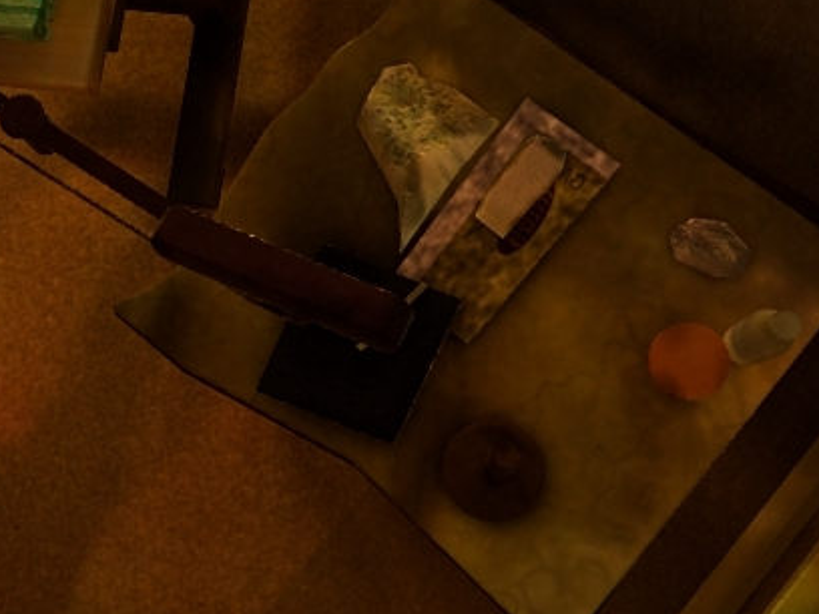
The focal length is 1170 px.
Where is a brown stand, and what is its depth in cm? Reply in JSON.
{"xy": [508, 472], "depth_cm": 110.2}
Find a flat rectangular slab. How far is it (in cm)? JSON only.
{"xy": [458, 269], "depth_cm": 118.8}
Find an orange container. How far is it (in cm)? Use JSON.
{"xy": [691, 366], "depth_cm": 109.5}
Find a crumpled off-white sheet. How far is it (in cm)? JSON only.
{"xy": [422, 115], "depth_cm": 121.5}
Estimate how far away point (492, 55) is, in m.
1.236
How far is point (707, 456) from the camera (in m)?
1.125
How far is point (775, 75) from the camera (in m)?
1.093
